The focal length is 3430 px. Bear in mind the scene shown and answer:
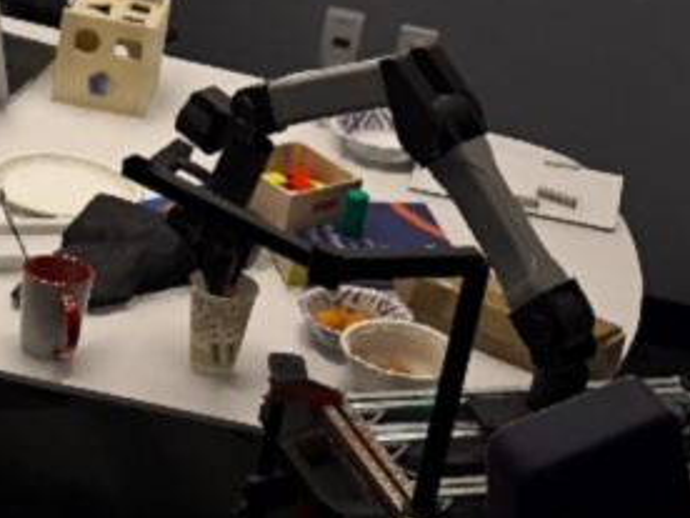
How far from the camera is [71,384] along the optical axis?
4.139 m

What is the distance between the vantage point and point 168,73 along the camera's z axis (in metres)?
5.094

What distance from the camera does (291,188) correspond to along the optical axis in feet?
14.893

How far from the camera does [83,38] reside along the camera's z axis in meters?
5.022

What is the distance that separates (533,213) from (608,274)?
7.18 inches

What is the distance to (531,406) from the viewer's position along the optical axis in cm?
394.1

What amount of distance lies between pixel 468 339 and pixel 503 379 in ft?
2.413

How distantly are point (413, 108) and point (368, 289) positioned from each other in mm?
651

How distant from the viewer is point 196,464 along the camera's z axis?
18.447ft

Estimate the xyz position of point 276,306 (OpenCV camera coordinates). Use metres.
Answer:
(-0.089, 0.061, 4.431)

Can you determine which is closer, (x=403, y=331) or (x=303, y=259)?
(x=303, y=259)

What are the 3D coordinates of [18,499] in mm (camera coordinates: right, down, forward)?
(-516, 380, 5420)

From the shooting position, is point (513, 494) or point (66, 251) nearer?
point (513, 494)

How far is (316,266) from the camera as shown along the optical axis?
3451 millimetres

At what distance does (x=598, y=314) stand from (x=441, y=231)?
0.241 meters

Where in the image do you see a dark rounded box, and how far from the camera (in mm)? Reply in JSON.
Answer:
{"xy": [541, 504], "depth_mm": 3625}

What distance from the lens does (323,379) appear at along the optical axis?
4.265 m

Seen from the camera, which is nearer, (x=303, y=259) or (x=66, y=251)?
(x=303, y=259)
